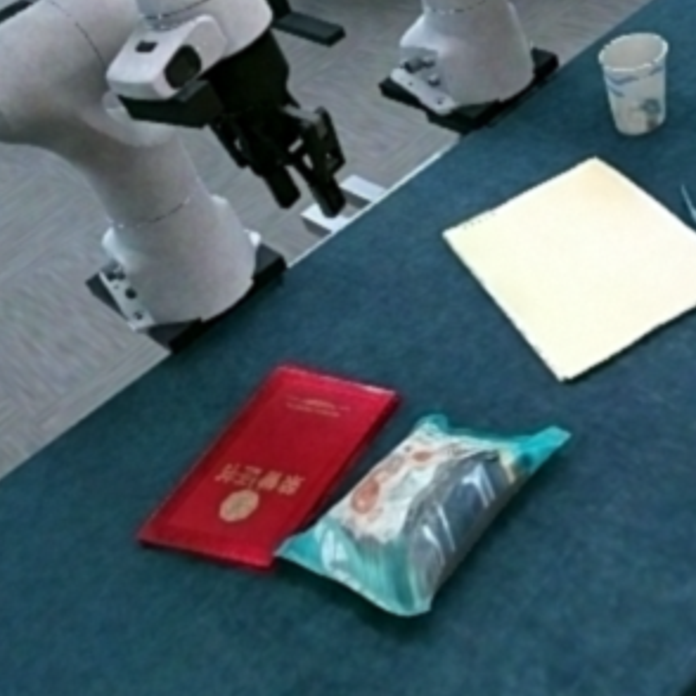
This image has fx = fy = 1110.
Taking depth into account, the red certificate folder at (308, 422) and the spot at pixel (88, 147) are 35.9 cm apart.
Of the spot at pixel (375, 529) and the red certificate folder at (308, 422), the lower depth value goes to the spot at pixel (375, 529).
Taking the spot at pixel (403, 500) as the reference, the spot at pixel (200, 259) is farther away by 28.0 cm.
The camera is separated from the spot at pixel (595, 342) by 111.8 cm.
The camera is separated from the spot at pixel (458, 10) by 139.6 cm.
